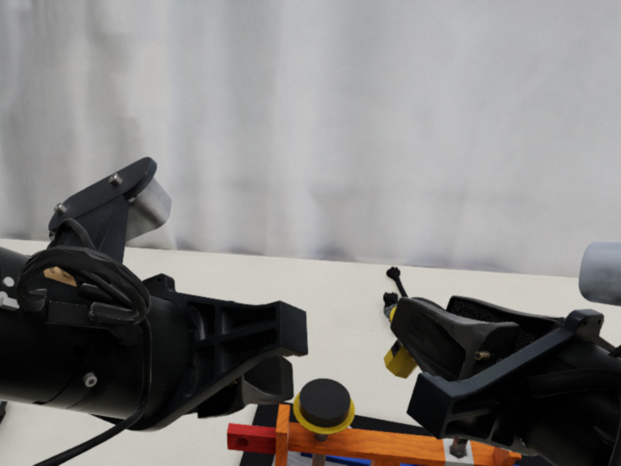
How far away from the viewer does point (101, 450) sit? 574 mm
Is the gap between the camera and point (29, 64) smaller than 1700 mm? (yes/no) yes
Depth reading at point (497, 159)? 752 mm
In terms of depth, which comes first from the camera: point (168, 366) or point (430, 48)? point (168, 366)
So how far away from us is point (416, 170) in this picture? 763 mm
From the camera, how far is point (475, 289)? 805 mm
